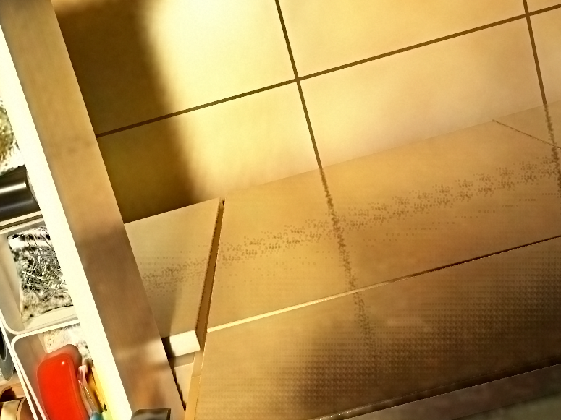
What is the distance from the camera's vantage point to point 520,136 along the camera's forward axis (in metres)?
1.078

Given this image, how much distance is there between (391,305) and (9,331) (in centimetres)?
27.5

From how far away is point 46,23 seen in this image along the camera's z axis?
1.892 feet

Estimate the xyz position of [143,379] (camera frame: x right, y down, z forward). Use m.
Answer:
(-0.092, 0.114, 0.571)

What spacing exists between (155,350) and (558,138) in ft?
1.933

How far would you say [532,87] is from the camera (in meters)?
1.346

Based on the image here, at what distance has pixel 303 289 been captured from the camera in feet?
2.397

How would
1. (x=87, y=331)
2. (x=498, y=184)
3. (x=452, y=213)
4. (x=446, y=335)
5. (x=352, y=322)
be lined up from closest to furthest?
(x=87, y=331), (x=446, y=335), (x=352, y=322), (x=452, y=213), (x=498, y=184)

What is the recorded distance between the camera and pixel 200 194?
1.363 m

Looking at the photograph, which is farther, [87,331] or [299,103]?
[299,103]

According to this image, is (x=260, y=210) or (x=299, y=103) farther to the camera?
(x=299, y=103)

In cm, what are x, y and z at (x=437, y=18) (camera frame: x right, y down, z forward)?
(23.6, -28.9, 131.9)

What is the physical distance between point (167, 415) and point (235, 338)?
0.524 m

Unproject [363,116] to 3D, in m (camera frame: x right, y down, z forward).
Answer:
(0.128, -0.146, 1.346)

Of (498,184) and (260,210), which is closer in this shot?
(498,184)

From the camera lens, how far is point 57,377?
1.968 feet

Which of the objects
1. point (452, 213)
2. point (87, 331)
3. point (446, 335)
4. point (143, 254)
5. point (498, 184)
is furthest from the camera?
point (143, 254)

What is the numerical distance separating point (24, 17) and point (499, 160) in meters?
0.621

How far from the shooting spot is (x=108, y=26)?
1303mm

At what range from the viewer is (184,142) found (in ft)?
4.412

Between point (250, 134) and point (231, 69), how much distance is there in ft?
0.346

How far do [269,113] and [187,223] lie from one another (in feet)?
0.951

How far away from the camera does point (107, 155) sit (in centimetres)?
134.5
